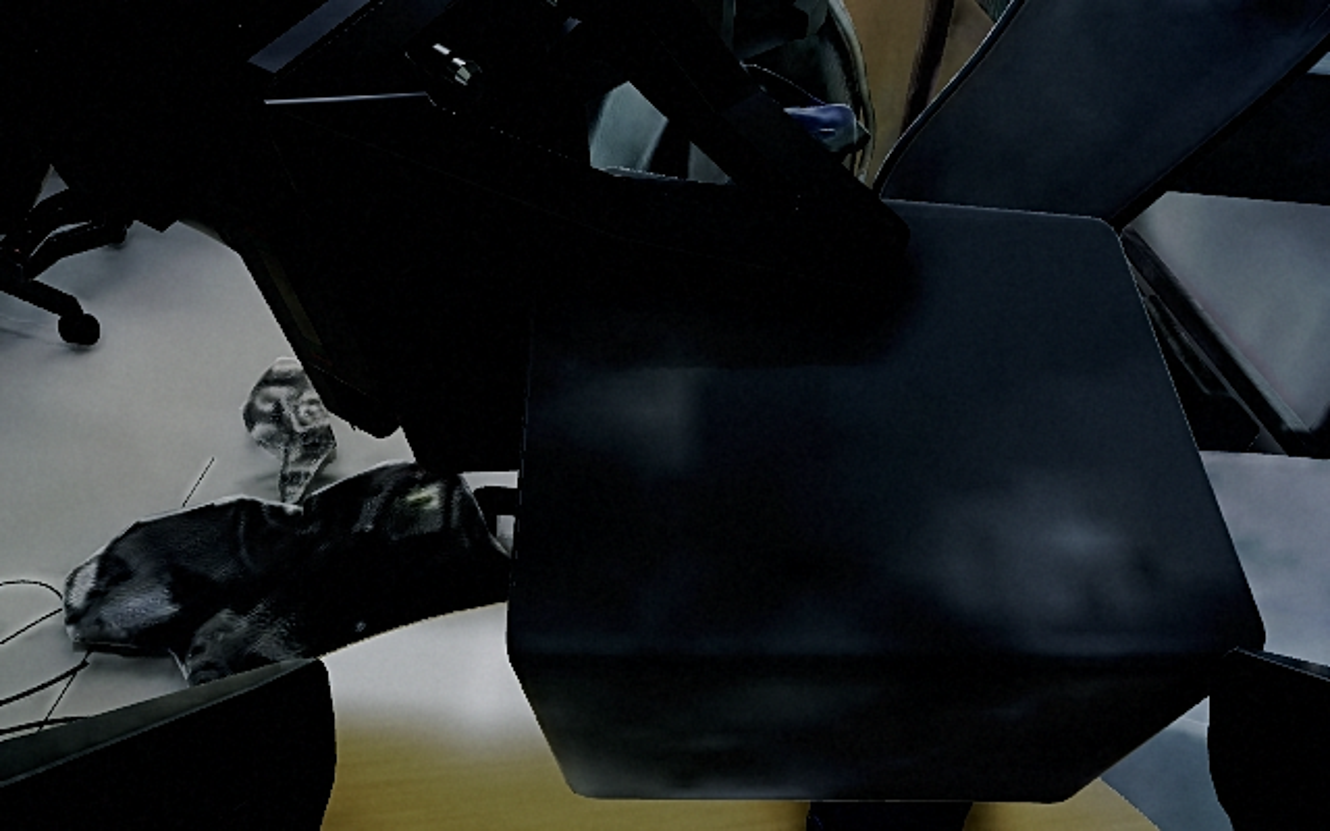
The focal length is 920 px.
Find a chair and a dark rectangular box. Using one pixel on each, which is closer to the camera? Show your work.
Chair: pixel (75, 333), depth ≈ 172.2 cm
Dark rectangular box: pixel (834, 499), depth ≈ 10.8 cm
Comparison: 10.8 < 172.2
Closer: dark rectangular box
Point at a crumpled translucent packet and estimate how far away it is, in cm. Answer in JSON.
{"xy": [275, 412], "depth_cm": 159.0}
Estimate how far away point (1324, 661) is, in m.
0.862
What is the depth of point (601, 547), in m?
0.104
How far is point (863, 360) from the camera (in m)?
0.119
